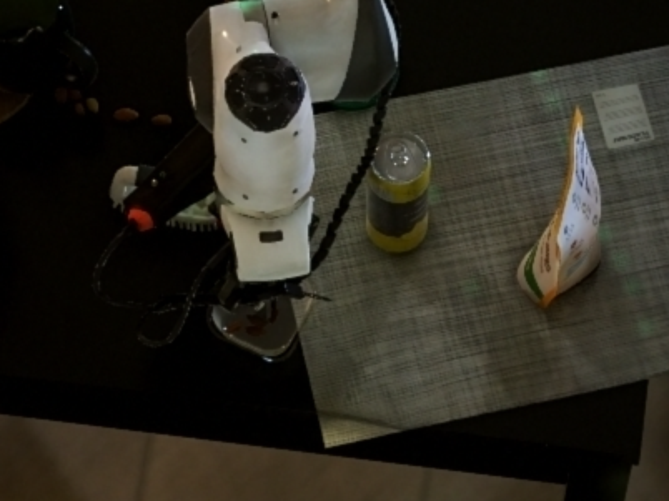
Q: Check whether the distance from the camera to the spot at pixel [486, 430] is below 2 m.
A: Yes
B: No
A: B
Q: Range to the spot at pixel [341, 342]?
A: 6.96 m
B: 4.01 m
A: B
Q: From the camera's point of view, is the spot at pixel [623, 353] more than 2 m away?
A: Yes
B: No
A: A
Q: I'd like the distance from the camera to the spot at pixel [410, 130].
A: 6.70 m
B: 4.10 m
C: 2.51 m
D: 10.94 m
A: B
